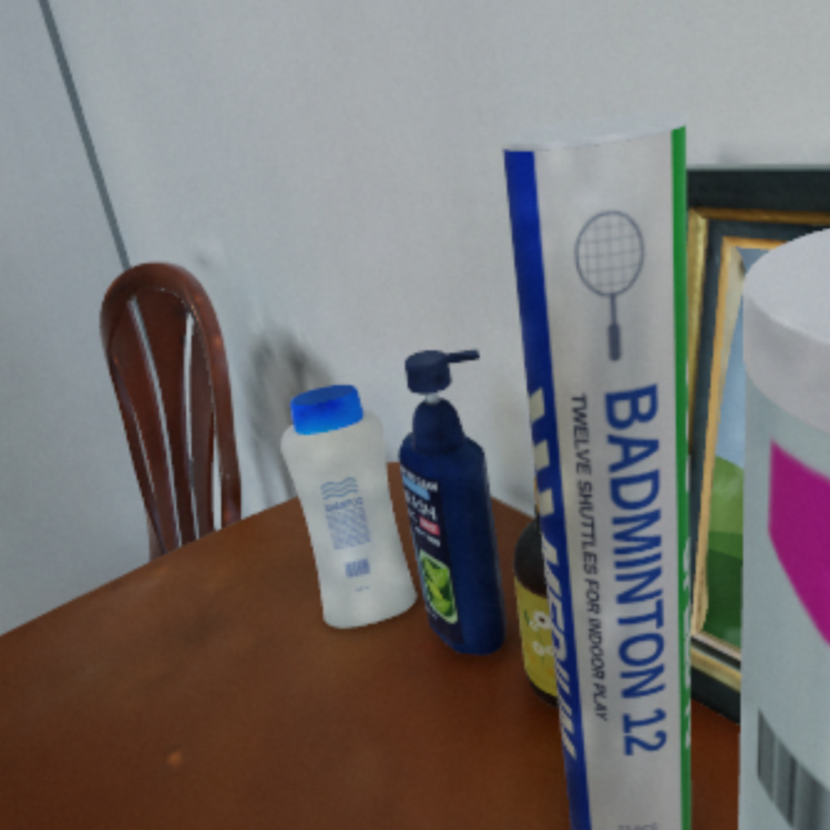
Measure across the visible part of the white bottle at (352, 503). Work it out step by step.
Real size ≈ 7.1 cm
Edge pixels: (303, 514), (389, 496)
Size in pixels = √((389 - 303)² + (514 - 496)²) = 88 px
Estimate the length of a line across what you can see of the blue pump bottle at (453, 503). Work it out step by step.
Real size ≈ 6.6 cm
Edge pixels: (407, 508), (491, 499)
Size in pixels = √((491 - 407)² + (508 - 499)²) = 84 px
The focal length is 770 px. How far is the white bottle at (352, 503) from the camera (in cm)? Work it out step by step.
Depth = focal length · real size / size in pixels = 770 · 7.1 / 88 = 62.1 cm
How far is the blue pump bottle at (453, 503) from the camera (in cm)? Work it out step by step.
Depth = focal length · real size / size in pixels = 770 · 6.6 / 84 = 60.5 cm
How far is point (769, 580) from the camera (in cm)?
10.4
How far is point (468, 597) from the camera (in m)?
0.583
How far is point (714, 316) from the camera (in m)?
0.465
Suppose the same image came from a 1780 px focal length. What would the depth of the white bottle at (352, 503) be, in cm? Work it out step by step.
Depth = focal length · real size / size in pixels = 1780 · 7.1 / 88 = 143.6 cm
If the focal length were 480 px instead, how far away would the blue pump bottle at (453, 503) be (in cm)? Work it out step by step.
Depth = focal length · real size / size in pixels = 480 · 6.6 / 84 = 37.7 cm
